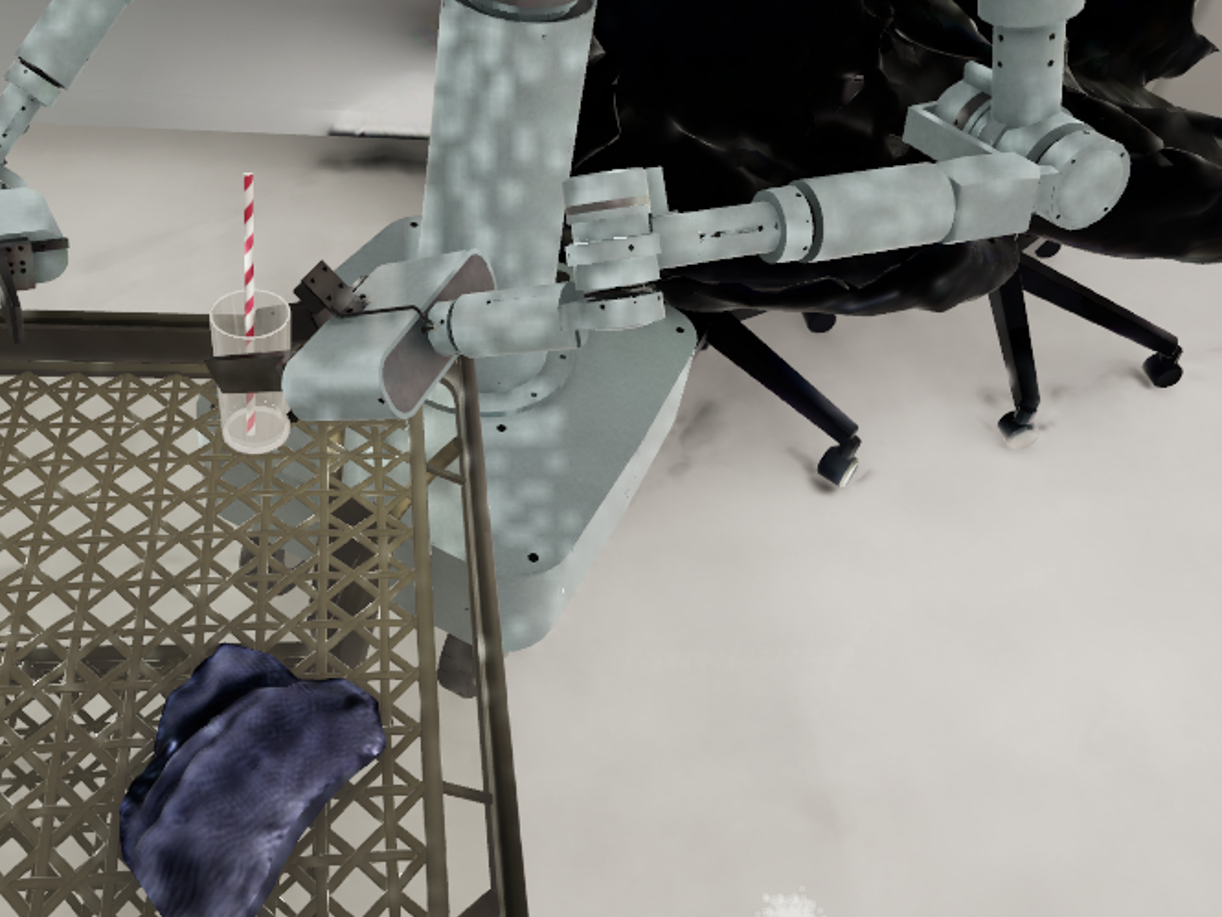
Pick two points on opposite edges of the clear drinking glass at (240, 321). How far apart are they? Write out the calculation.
True span ≈ 6.1 cm
Edge pixels: (209, 324), (290, 317)
Span in pixels = √((290 − 209)² + (324 − 317)²) = 81 px
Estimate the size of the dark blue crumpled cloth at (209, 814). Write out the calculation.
True span ≈ 15.6 cm
Edge pixels: (149, 898), (307, 680)
Span in pixels = √((307 − 149)² + (898 − 680)²) = 269 px
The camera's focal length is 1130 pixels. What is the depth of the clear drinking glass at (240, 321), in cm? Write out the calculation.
Depth = focal length × true span / span in pixels = 1130 × 6.1 / 81 = 85.1 cm
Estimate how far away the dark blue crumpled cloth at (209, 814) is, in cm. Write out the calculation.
Depth = focal length × true span / span in pixels = 1130 × 15.6 / 269 = 65.5 cm
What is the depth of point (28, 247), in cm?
83.9
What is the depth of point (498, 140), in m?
1.202
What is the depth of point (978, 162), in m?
0.742
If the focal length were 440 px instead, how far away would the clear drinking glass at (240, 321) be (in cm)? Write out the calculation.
Depth = focal length × true span / span in pixels = 440 × 6.1 / 81 = 33.1 cm
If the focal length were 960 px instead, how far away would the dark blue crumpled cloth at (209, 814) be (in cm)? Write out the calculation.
Depth = focal length × true span / span in pixels = 960 × 15.6 / 269 = 55.7 cm
